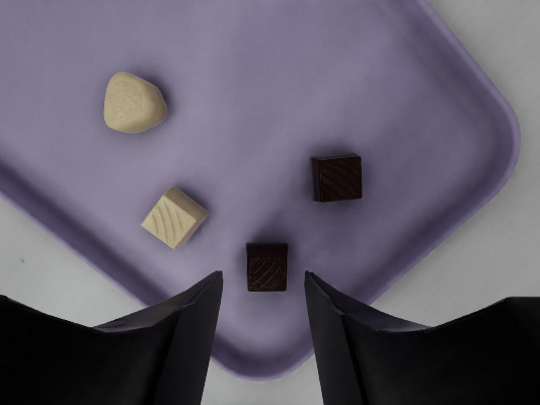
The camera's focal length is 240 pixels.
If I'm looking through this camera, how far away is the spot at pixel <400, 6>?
0.120 m.

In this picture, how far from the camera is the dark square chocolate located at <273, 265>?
0.135 m.

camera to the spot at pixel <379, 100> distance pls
0.133 m.

